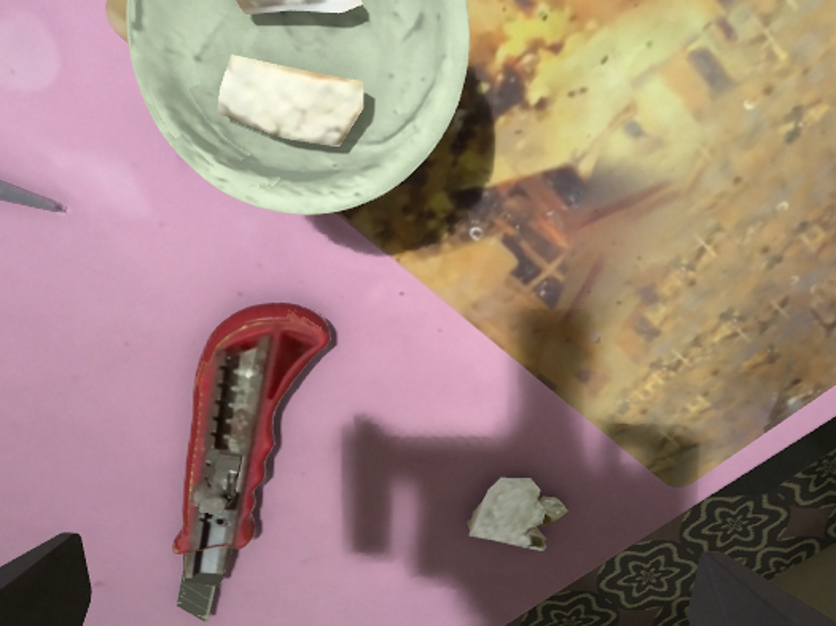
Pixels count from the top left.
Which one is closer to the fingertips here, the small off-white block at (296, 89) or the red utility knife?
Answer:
The answer is the small off-white block.
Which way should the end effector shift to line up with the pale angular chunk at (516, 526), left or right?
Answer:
From what I can see, right.
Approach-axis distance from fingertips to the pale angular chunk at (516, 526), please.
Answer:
6.8in from the fingertips.
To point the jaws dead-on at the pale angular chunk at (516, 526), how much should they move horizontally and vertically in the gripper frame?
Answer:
The gripper should go 2.5in to the right and 5.5in down.
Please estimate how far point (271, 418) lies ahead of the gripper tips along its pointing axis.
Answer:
Point (271, 418): 6.3in.
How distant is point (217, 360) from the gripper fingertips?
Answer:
The fingertips are 6.9in from point (217, 360).
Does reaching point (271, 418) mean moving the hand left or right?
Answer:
left
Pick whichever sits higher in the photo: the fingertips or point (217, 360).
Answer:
In the photo, point (217, 360) appears higher than the fingertips.
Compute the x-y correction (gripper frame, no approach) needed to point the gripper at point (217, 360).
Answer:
Aligning the claw with point (217, 360) in the tool frame takes 2.8in to the left and 1.7in down.
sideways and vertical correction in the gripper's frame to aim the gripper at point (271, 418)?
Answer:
The sideways and vertical offset from the gripper's axis to point (271, 418) is 2.0in to the left and 3.0in down.
